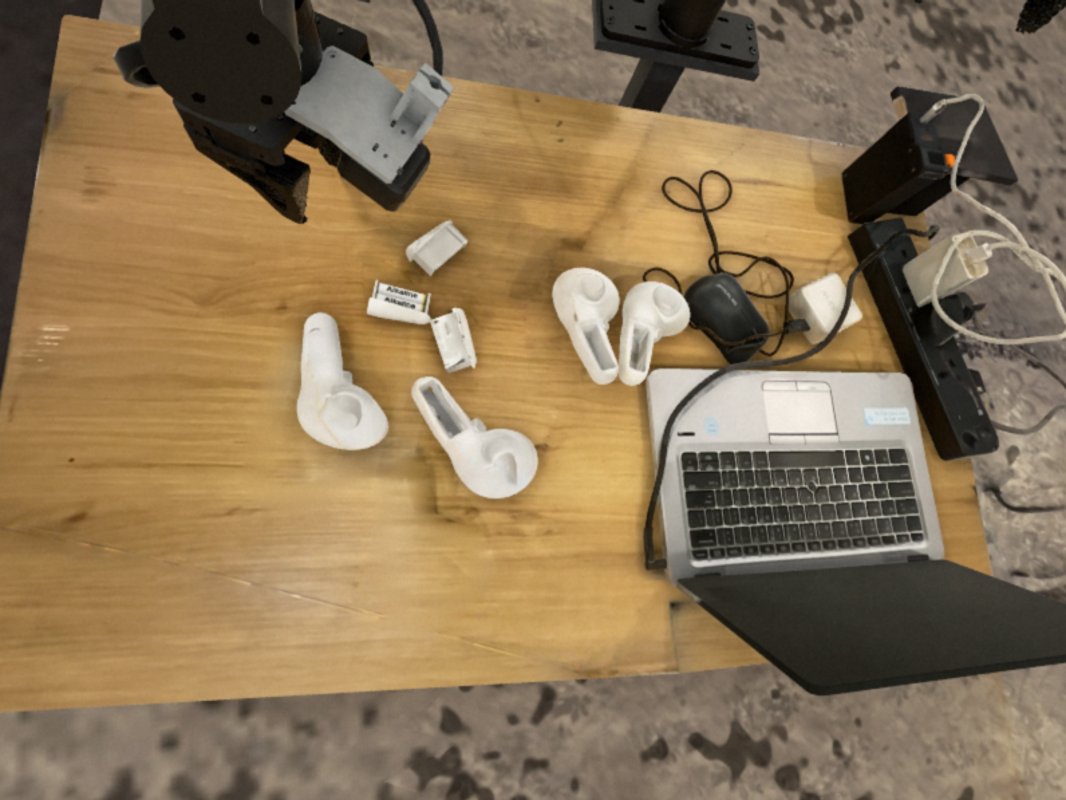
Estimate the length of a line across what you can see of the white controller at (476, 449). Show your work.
Actual span ≈ 10.9 cm
Endpoints: (422, 414), (528, 482)
Span in the image = sqrt((528 - 422)^2 + (482 - 414)^2) = 126 px
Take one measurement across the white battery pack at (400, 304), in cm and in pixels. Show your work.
Actual span ≈ 4.9 cm
Endpoints: (372, 297), (427, 311)
Span in the image = sqrt((427 - 372)^2 + (311 - 297)^2) = 57 px
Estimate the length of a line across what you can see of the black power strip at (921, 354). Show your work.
Actual span ≈ 6.4 cm
Endpoints: (901, 363), (955, 340)
Span in the image = sqrt((955 - 901)^2 + (363 - 340)^2) = 59 px
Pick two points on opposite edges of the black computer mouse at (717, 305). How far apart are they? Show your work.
Actual span ≈ 8.1 cm
Endpoints: (698, 278), (741, 340)
Span in the image = sqrt((741 - 698)^2 + (340 - 278)^2) = 75 px
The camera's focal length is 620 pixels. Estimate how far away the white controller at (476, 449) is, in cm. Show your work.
Distance from the camera = focal length * actual span / span in the image = 620 * 10.9 / 126 = 53.6 cm
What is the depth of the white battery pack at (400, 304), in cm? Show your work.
Distance from the camera = focal length * actual span / span in the image = 620 * 4.9 / 57 = 53.3 cm
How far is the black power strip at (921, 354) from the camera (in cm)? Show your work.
Distance from the camera = focal length * actual span / span in the image = 620 * 6.4 / 59 = 67.3 cm
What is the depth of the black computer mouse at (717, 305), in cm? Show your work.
Distance from the camera = focal length * actual span / span in the image = 620 * 8.1 / 75 = 67.0 cm
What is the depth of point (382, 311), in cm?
55.8
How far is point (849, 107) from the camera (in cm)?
110.6
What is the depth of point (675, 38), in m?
0.724
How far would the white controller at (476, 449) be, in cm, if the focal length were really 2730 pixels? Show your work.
Distance from the camera = focal length * actual span / span in the image = 2730 * 10.9 / 126 = 236.2 cm
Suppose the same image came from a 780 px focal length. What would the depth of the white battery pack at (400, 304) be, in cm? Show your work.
Distance from the camera = focal length * actual span / span in the image = 780 * 4.9 / 57 = 67.1 cm
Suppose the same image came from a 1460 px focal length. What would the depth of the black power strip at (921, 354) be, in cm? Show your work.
Distance from the camera = focal length * actual span / span in the image = 1460 * 6.4 / 59 = 158.4 cm
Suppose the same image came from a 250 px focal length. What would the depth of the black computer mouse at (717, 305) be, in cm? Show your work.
Distance from the camera = focal length * actual span / span in the image = 250 * 8.1 / 75 = 27.0 cm
